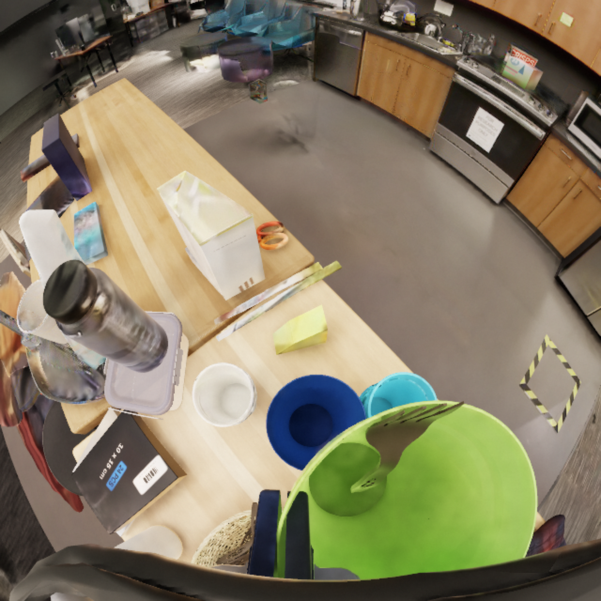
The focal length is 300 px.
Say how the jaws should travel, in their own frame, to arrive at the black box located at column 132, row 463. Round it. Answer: Left 25 centimeters, down 24 centimeters and forward 21 centimeters.
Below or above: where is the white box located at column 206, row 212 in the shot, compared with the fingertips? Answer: Above.
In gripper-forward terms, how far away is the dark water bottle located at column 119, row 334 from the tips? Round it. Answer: Approximately 21 centimeters.
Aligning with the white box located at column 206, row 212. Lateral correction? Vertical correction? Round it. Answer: Left 11 centimeters and up 10 centimeters.
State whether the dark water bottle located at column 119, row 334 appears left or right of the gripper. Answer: Left.
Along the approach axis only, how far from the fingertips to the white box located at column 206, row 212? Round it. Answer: Approximately 31 centimeters.
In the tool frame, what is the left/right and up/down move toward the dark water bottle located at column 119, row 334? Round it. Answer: Left 20 centimeters and down 3 centimeters.
